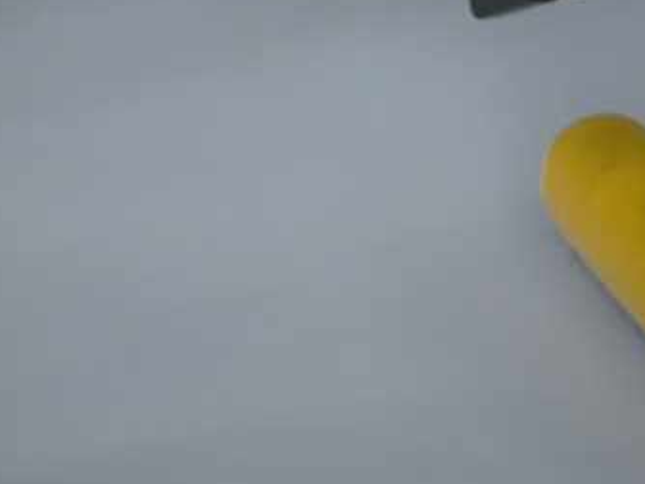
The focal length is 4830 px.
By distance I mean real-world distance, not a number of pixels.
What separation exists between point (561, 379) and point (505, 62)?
103 millimetres

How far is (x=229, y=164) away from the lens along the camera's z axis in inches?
25.81

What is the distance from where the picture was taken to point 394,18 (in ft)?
2.301

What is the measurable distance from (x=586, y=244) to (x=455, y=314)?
0.062 feet

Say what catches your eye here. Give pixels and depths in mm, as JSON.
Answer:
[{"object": "yellow screwdriver handle", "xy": [622, 204], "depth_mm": 598}]

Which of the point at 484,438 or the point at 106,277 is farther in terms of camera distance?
the point at 106,277

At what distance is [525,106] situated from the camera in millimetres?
669

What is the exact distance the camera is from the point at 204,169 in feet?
2.146

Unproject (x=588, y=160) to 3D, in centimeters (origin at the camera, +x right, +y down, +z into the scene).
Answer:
(3.4, -1.0, 61.1)

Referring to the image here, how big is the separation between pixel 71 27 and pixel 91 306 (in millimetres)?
97

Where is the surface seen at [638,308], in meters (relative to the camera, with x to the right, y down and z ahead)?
(0.038, 0.008, 0.588)

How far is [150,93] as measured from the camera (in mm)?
680

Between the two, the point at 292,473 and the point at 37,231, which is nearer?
the point at 292,473

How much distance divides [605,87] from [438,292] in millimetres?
70

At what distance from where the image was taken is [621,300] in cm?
59.6

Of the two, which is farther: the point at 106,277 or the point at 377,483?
the point at 106,277

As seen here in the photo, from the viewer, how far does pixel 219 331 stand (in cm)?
60.7

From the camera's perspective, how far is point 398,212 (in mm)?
638
